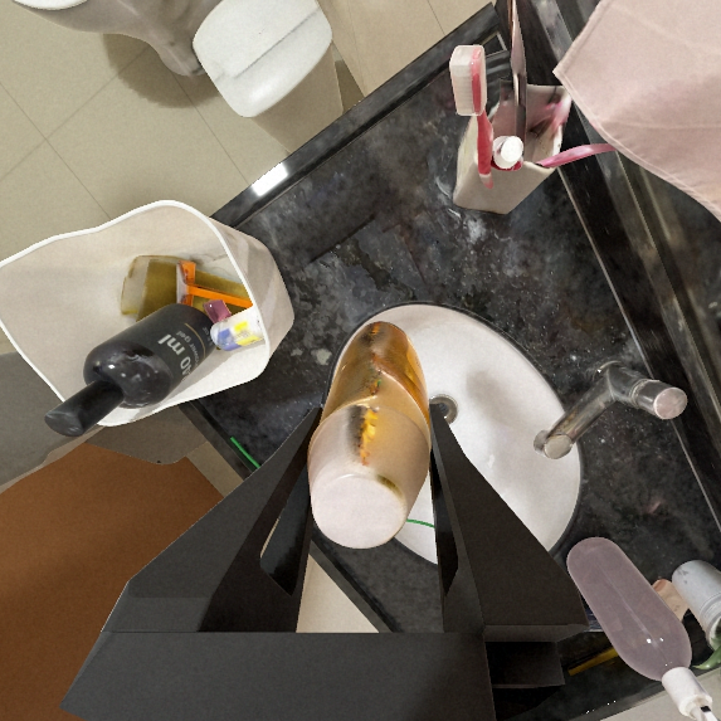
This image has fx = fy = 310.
Depth-wise, along the approach, the red toothbrush at (x=485, y=135) lies in front of the fingers by 14 centimeters.
The distance separating the chrome tap at (x=613, y=373) from the fingertips is 31 centimeters.
The left-right offset of the pump soap bottle at (x=617, y=586) with respect to the end effector is 25 centimeters right.
Taken left-right from the claw, the red toothbrush at (x=485, y=135) is located 6 centimeters right.
